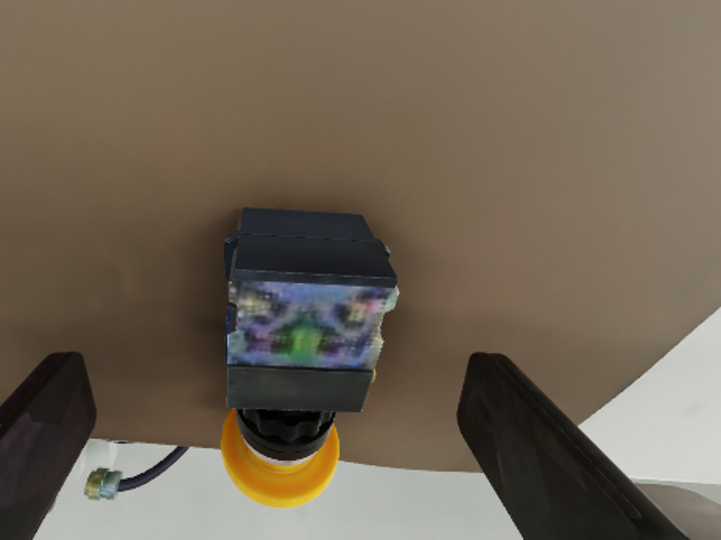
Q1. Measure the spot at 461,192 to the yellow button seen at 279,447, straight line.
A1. about 79 mm

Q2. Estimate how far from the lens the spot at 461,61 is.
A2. about 74 mm

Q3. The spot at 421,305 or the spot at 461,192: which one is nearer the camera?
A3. the spot at 461,192

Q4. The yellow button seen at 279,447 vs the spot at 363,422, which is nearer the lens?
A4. the yellow button seen at 279,447

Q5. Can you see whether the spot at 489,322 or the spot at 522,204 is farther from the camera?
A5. the spot at 489,322

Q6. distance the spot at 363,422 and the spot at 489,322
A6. about 66 mm

